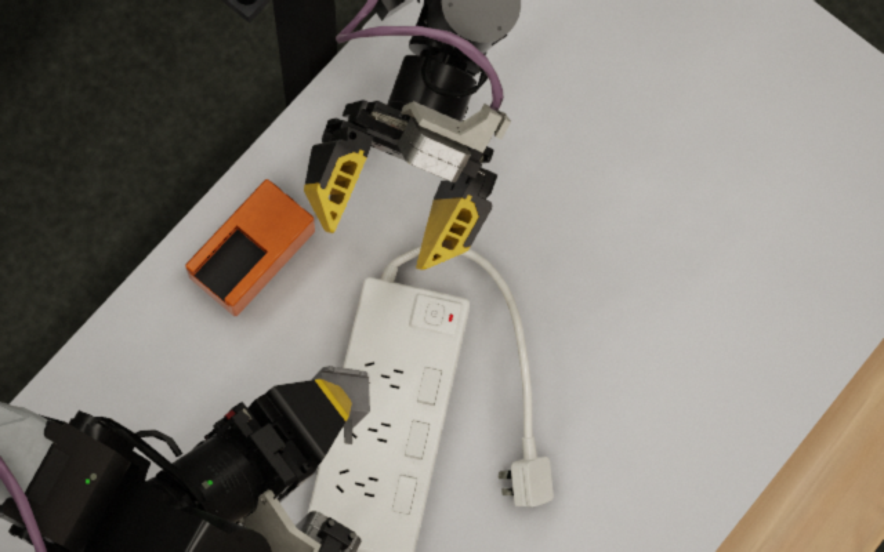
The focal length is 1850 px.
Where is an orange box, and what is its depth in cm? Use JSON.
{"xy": [267, 243], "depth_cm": 146.5}
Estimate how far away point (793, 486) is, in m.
1.485
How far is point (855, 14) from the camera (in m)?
2.252
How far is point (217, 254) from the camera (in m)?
1.472
